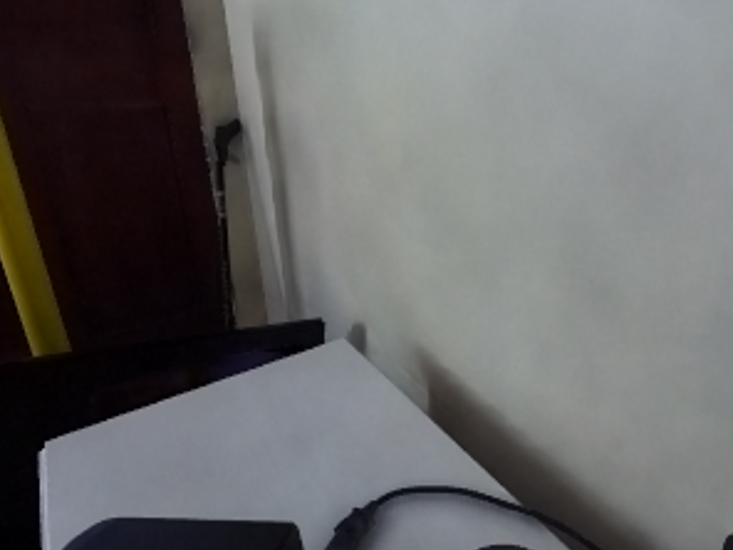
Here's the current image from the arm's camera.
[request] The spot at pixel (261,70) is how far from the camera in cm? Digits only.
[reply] 125.6
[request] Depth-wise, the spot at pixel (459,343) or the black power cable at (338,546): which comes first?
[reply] black power cable at (338,546)
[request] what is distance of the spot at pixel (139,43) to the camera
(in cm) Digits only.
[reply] 140.3
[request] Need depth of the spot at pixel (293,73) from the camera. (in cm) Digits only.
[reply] 105.7
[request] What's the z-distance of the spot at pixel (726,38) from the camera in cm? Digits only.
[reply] 27.3
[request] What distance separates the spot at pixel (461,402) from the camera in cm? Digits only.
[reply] 72.7
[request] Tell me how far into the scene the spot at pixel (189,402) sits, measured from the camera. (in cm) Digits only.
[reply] 72.5
